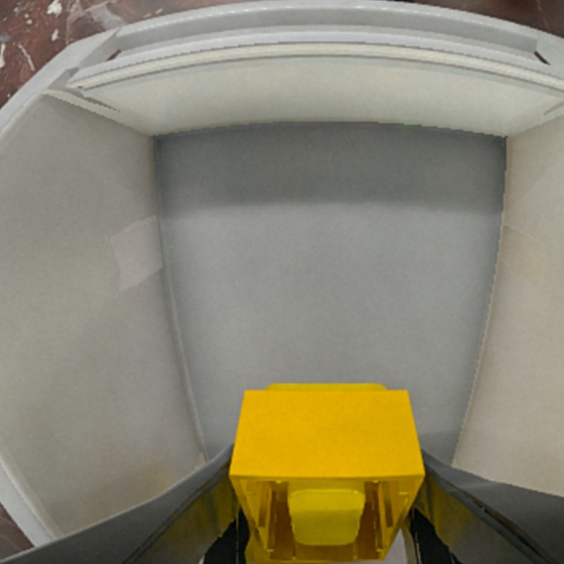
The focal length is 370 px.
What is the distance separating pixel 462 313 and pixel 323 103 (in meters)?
0.074

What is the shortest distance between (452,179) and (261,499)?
0.095 m

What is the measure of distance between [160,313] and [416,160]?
8.5 cm

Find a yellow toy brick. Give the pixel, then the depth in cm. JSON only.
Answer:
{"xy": [299, 478], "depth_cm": 5.1}

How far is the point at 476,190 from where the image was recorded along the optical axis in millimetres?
93

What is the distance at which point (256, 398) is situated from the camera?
0.219 feet

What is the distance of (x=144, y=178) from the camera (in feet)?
0.318

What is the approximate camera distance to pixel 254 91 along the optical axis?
7.1 centimetres

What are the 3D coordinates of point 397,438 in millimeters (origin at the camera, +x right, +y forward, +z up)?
(19, 56, -26)

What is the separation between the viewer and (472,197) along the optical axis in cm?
9.4

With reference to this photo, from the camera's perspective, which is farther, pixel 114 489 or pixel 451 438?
pixel 451 438

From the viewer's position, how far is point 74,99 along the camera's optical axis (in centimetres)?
6.0

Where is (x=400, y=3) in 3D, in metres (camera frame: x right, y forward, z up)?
(0.021, 0.058, 0.057)

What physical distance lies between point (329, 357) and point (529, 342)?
0.060 meters

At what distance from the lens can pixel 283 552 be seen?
77 mm

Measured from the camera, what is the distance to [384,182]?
0.316ft

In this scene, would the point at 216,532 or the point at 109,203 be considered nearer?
the point at 216,532

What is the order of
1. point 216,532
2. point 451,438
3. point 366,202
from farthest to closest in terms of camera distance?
point 451,438, point 366,202, point 216,532
